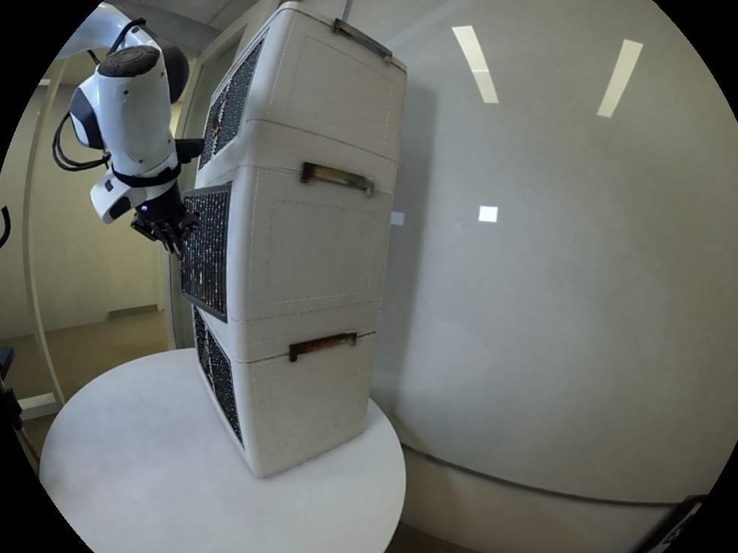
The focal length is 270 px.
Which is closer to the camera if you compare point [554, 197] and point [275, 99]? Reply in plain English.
Between point [554, 197] and point [275, 99], the one more in the foreground is point [275, 99].

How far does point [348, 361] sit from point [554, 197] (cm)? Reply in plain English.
The segment joining point [554, 197] and point [348, 361] has a length of 54.2 centimeters.

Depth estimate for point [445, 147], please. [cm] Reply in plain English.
In camera coordinates, point [445, 147] has a depth of 58.5 centimeters.

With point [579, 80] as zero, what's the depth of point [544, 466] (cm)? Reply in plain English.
Point [544, 466] is more remote from the camera than point [579, 80] by 11.0 centimeters.

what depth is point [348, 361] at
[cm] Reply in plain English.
From the lens, point [348, 361] is about 48.9 centimeters away.

